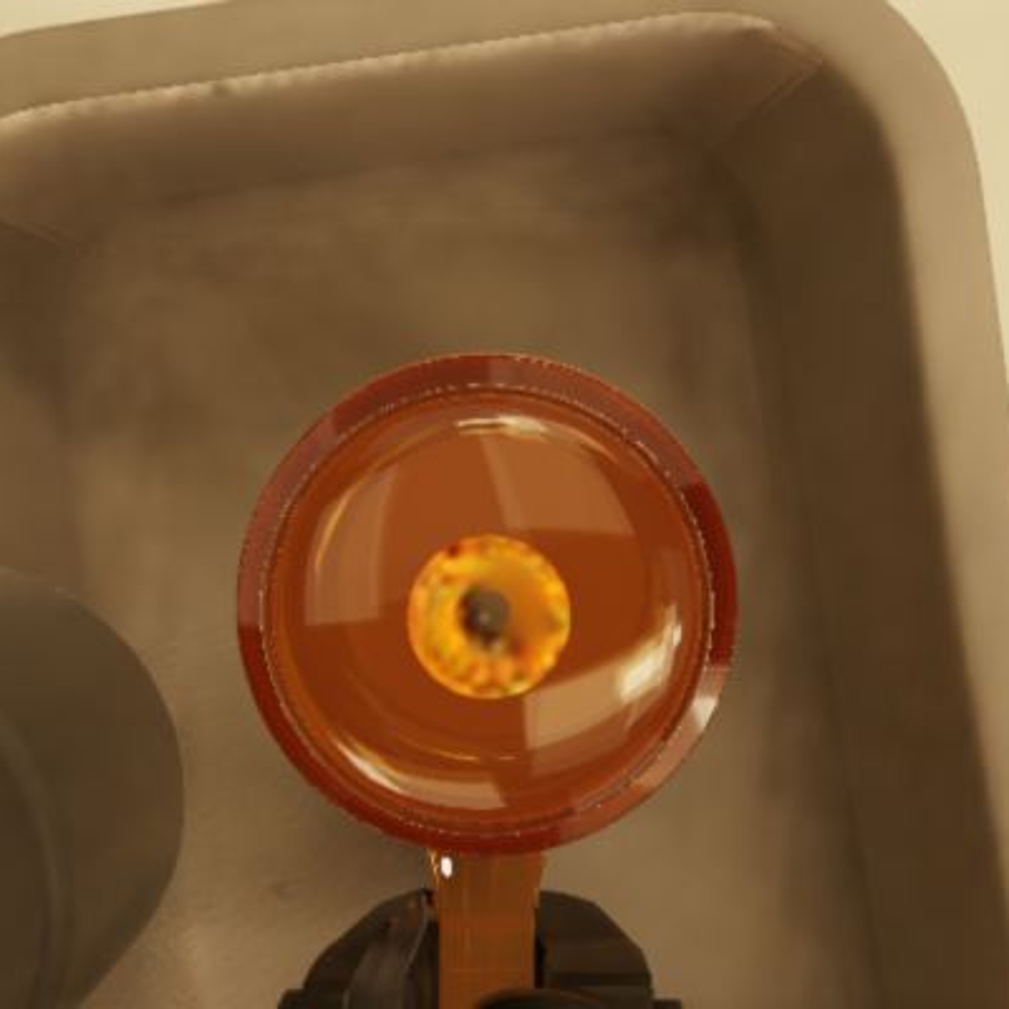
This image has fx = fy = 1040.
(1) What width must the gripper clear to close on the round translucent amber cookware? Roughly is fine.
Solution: about 9 centimeters
